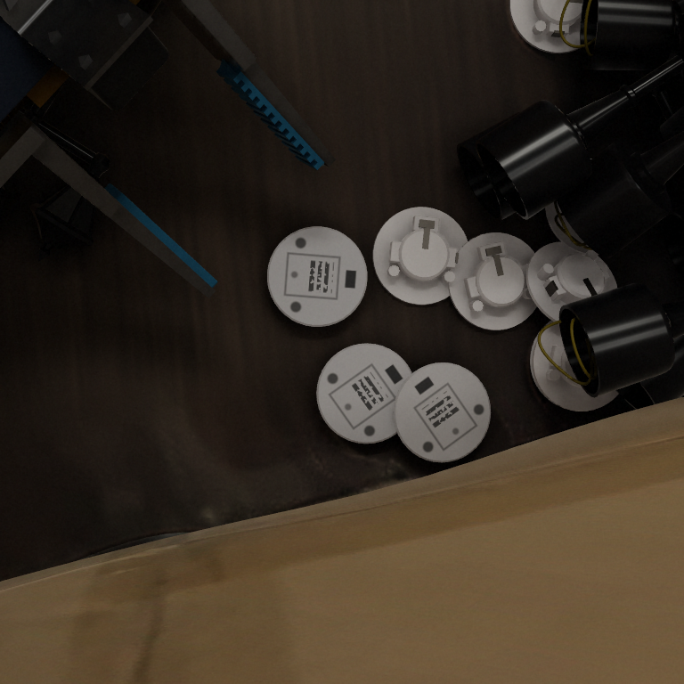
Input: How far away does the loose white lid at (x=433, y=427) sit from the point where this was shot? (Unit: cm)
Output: Estimated at 48.0 centimeters.
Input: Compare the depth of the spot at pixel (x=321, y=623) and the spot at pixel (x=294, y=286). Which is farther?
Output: The spot at pixel (x=294, y=286), it's more distant.
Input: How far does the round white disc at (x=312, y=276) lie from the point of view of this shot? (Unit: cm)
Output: Approximately 47.8 centimeters.
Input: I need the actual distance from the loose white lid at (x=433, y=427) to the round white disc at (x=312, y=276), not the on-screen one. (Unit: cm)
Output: Best guess: 7.5 centimeters.
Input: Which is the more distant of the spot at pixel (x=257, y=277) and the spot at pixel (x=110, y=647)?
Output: The more distant is the spot at pixel (x=257, y=277).
